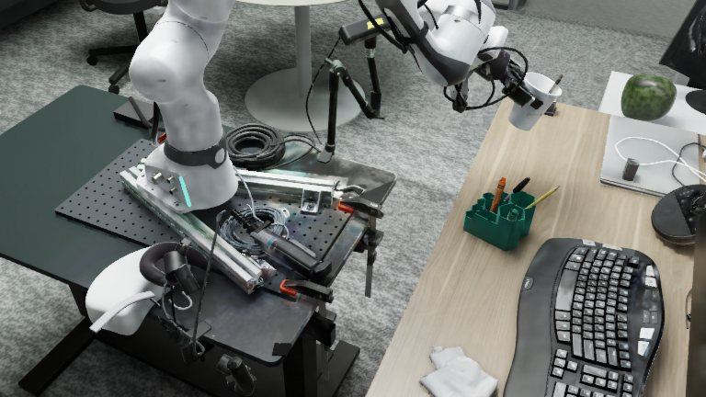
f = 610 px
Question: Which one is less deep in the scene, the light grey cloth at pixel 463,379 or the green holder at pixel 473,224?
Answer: light grey cloth

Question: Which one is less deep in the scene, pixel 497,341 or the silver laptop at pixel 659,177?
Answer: pixel 497,341

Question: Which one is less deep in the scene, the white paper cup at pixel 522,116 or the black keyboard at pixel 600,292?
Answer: black keyboard

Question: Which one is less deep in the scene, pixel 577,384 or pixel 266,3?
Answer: pixel 577,384

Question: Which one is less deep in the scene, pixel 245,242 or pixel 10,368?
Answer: pixel 245,242

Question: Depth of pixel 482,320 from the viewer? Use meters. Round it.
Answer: 1.2

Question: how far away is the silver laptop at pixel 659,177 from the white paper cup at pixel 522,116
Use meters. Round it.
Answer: 0.4

